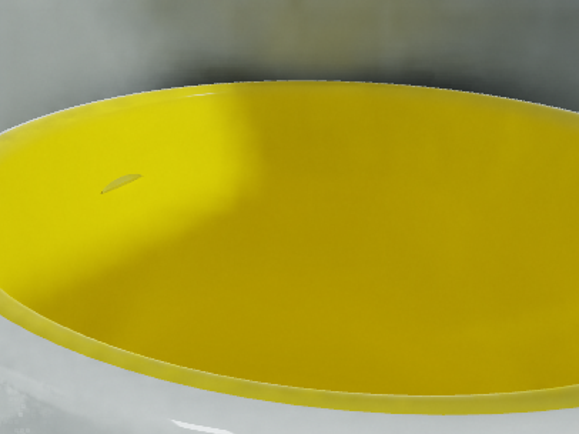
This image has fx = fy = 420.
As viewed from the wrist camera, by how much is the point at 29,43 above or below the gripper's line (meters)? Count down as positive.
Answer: -0.061
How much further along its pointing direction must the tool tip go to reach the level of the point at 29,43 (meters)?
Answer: 0.026
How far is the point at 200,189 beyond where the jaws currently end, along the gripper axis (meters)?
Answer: 0.012
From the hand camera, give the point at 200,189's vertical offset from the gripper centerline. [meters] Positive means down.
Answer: -0.033
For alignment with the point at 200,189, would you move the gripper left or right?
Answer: left
